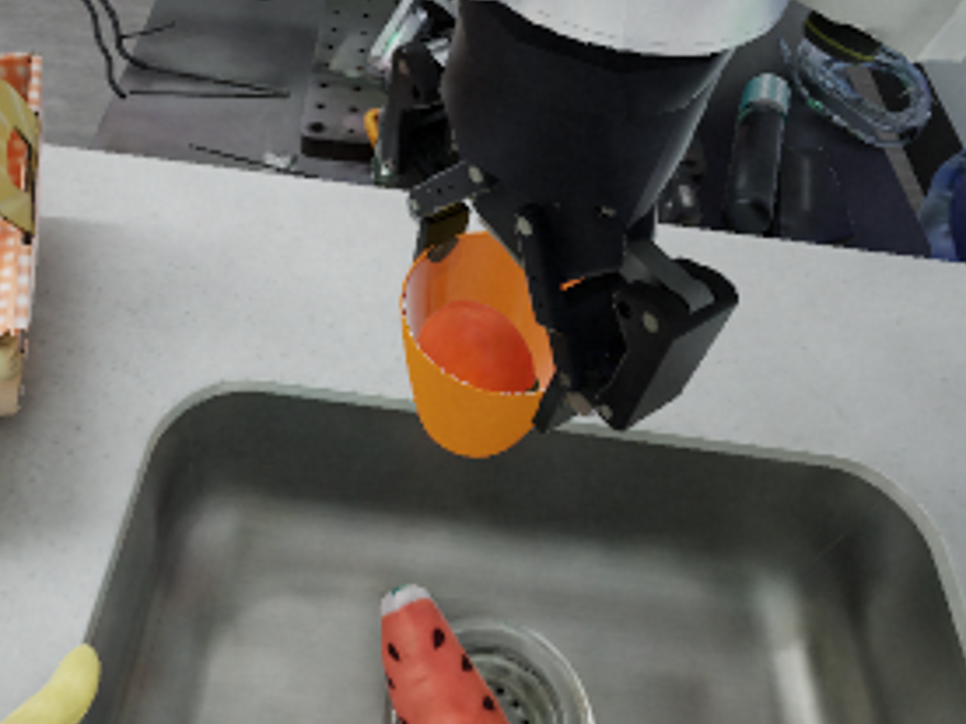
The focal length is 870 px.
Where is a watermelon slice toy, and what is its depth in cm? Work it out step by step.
Pixel: (449, 694)
Edges: (394, 706), (475, 665)
Size in pixels = √((475 − 394)² + (706 − 665)²) = 91 px
True size ≈ 4.8 cm
Depth = focal length × true size / size in pixels = 870 × 4.8 / 91 = 45.9 cm
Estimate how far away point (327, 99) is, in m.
0.661
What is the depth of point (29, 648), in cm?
34.5
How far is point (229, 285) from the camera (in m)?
0.474
